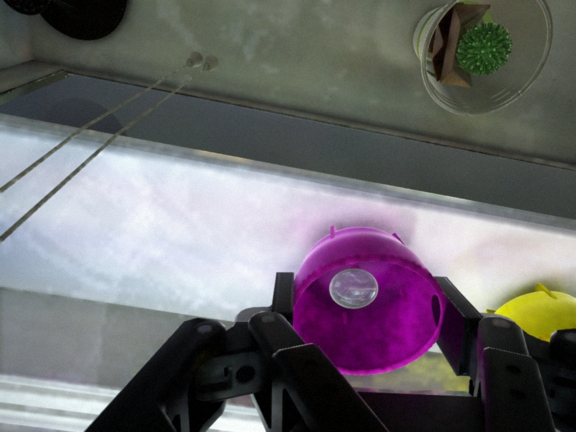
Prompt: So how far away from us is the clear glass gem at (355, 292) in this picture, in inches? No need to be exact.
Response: 7

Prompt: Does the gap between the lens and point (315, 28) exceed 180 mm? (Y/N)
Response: Y

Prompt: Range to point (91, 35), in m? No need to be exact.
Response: 0.40

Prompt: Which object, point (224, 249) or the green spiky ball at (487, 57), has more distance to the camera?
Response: green spiky ball at (487, 57)

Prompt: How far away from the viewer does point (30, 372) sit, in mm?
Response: 162

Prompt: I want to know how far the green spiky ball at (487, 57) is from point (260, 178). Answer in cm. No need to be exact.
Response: 24

